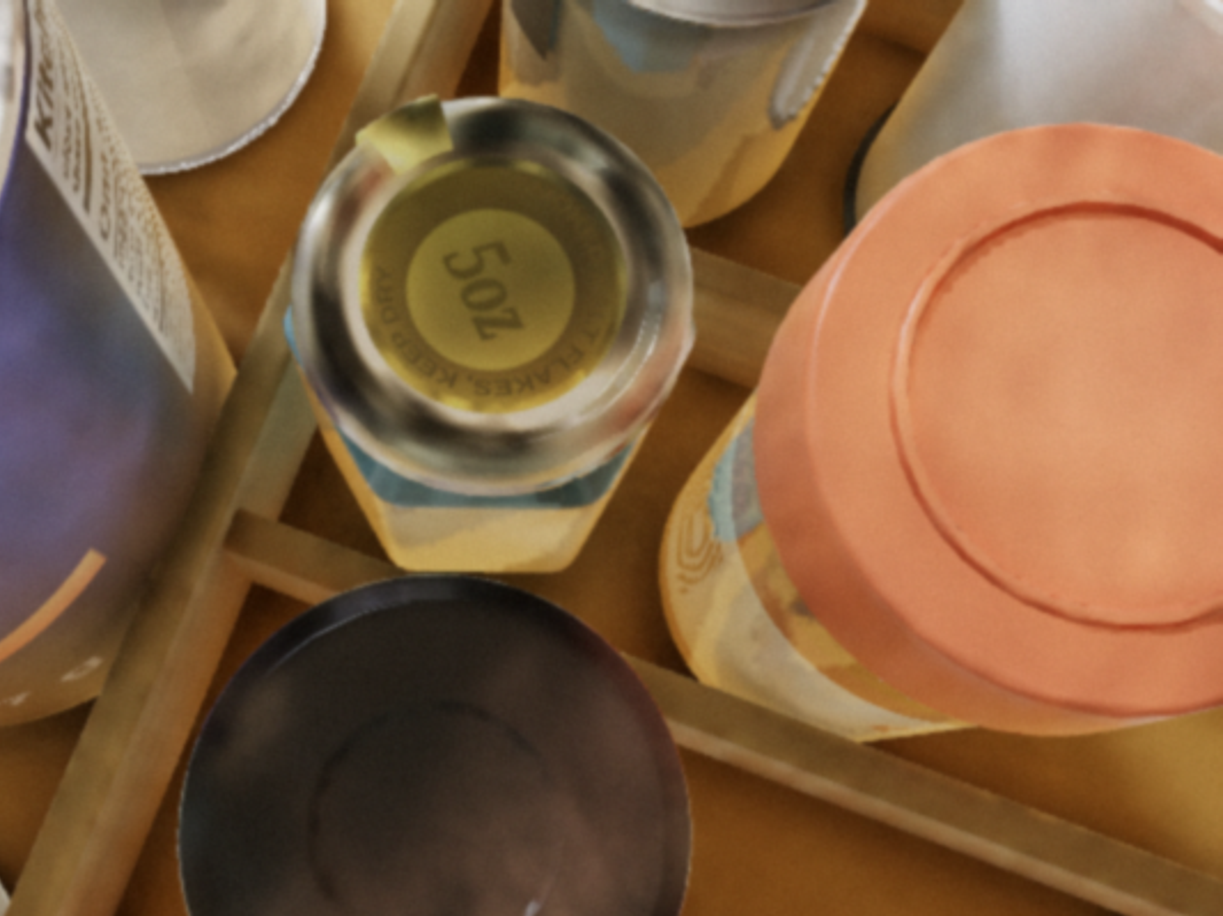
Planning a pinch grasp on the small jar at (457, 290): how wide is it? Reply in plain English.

0.045 m

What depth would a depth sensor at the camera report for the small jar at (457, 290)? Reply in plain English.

The depth is 0.175 m.

